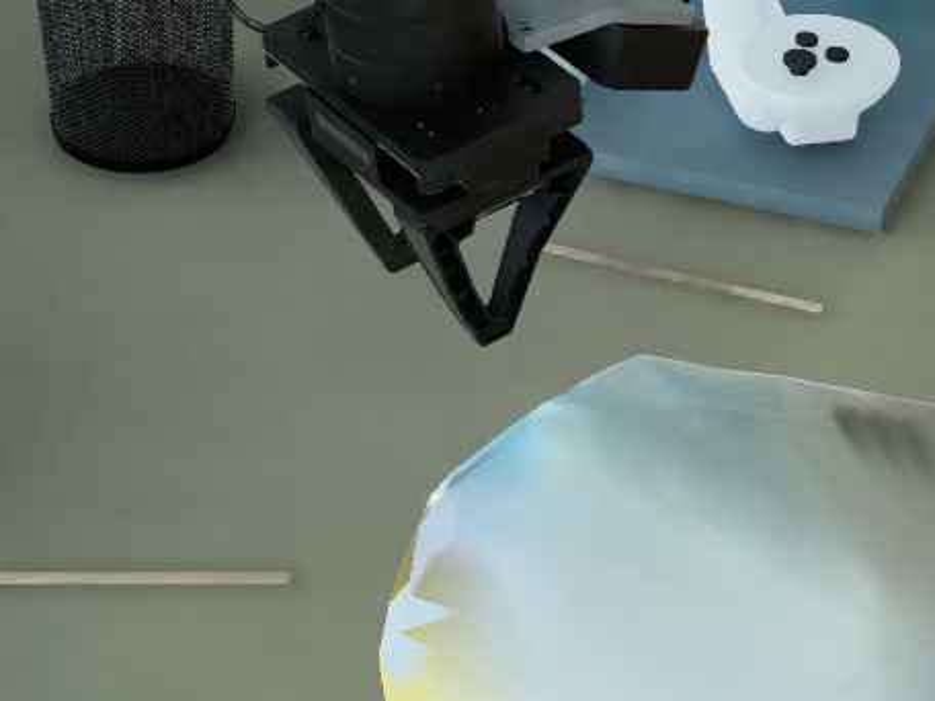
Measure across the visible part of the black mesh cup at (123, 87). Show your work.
Physical span ≈ 8.1 cm
Endpoints: (47, 87), (233, 87)
Span in the image = 233 - 47 = 186 px
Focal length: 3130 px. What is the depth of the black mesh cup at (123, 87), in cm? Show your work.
Distance from the camera = focal length × physical span / span in the image = 3130 × 8.1 / 186 = 136.3 cm
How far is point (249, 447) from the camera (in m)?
1.234
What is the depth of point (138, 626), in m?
1.150
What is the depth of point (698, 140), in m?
1.397
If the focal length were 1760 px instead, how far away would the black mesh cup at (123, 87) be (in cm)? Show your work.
Distance from the camera = focal length × physical span / span in the image = 1760 × 8.1 / 186 = 76.6 cm
